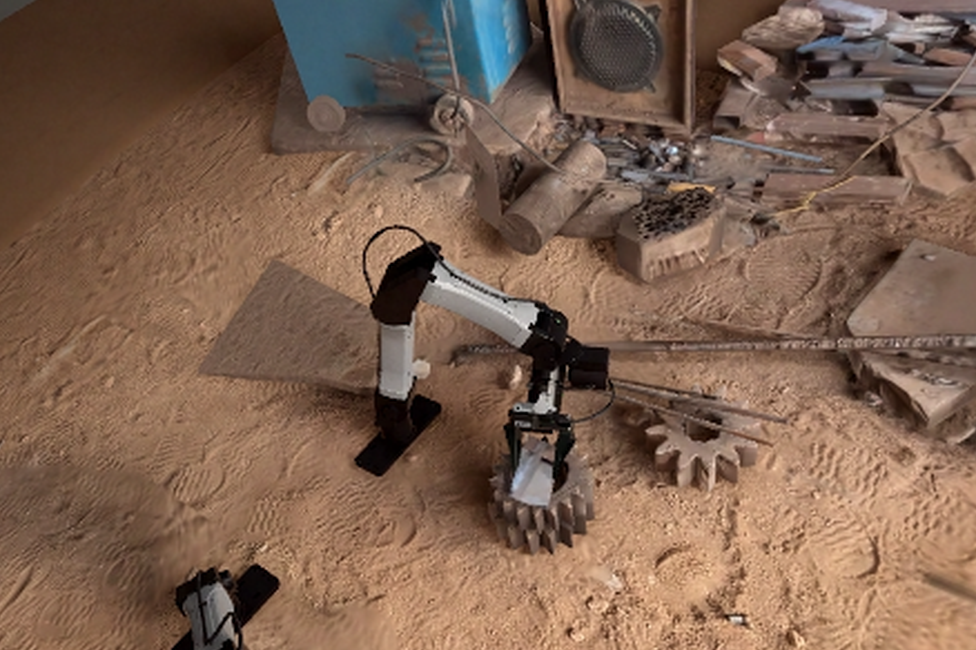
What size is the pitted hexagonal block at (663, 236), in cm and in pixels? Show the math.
Real size ≈ 22.3 cm
Edge pixels: (617, 252), (724, 216)
Apparent size = √((724 - 617)² + (252 - 216)²) = 113 px
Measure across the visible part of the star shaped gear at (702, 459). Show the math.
Real size ≈ 16.2 cm
Edge pixels: (646, 442), (737, 470)
Apparent size = √((737 - 646)² + (470 - 442)²) = 95 px
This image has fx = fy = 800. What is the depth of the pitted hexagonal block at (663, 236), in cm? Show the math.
Depth = focal length · real size / apparent size = 800 · 22.3 / 113 = 157.9 cm
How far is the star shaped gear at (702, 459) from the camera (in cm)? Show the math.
Depth = focal length · real size / apparent size = 800 · 16.2 / 95 = 136.4 cm
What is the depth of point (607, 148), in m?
1.92
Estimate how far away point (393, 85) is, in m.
1.95
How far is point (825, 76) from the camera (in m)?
1.84
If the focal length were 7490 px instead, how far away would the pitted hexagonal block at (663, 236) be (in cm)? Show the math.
Depth = focal length · real size / apparent size = 7490 · 22.3 / 113 = 1478.1 cm
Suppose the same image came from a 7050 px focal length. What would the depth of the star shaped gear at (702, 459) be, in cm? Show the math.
Depth = focal length · real size / apparent size = 7050 · 16.2 / 95 = 1202.2 cm
